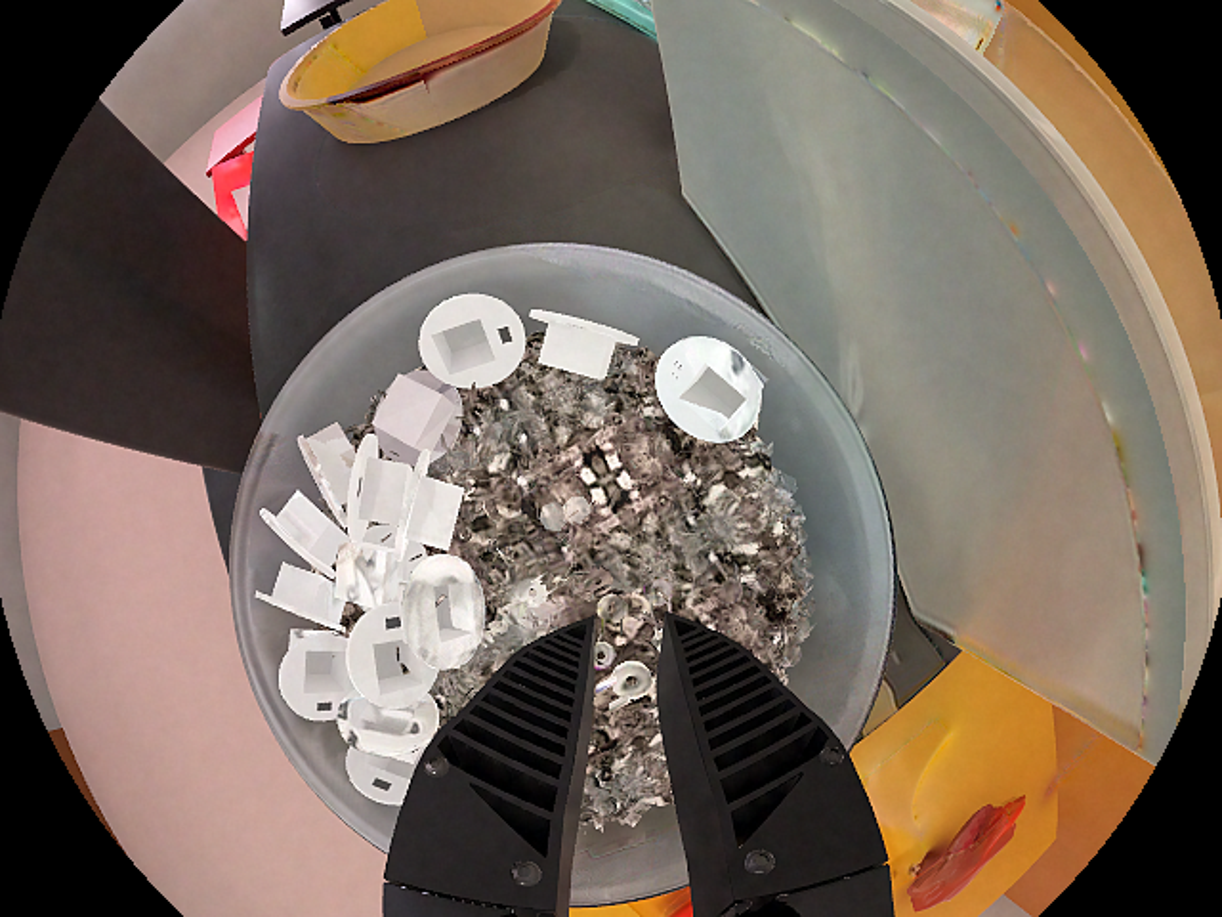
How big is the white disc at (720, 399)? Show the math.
Actual size ≈ 3.6 cm
Edge pixels: (666, 350), (750, 427)
Size in the image = √((750 − 666)² + (427 − 350)²) = 114 px
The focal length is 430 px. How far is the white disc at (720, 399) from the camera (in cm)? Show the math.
Depth = focal length × actual size ÷ size in the image = 430 × 3.6 ÷ 114 = 13.6 cm
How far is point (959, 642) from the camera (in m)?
0.114
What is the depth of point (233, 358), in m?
0.208
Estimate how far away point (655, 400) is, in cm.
15.4
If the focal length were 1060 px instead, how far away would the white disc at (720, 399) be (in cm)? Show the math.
Depth = focal length × actual size ÷ size in the image = 1060 × 3.6 ÷ 114 = 33.5 cm
